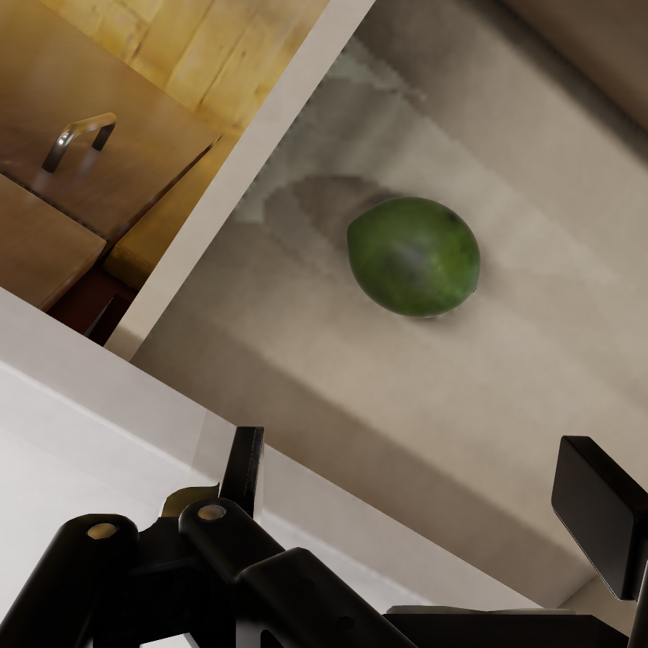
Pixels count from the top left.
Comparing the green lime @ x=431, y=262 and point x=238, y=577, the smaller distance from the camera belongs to point x=238, y=577.
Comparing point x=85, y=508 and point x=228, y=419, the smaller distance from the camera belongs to point x=85, y=508.
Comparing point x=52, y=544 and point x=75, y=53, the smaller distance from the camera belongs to point x=52, y=544.
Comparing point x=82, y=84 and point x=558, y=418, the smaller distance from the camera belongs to point x=558, y=418.
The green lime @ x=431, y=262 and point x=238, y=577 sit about 20.7 centimetres from each other.
